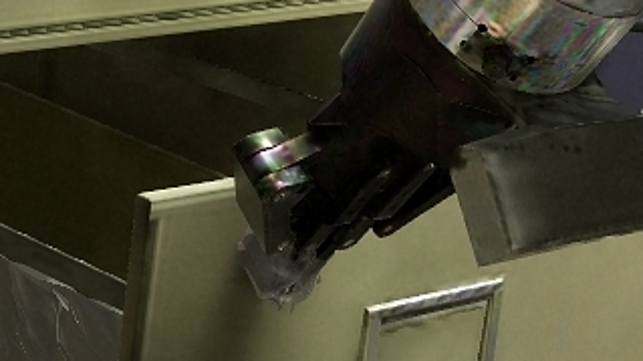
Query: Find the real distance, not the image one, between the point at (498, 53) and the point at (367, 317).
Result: Somewhere around 0.8 feet.
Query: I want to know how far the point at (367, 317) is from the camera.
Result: Maybe 4.4 feet.
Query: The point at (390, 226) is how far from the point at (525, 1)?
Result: My estimate is 0.6 feet.
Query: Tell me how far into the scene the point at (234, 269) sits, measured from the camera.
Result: About 4.2 feet from the camera.
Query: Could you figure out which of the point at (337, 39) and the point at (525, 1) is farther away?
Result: The more distant is the point at (337, 39).
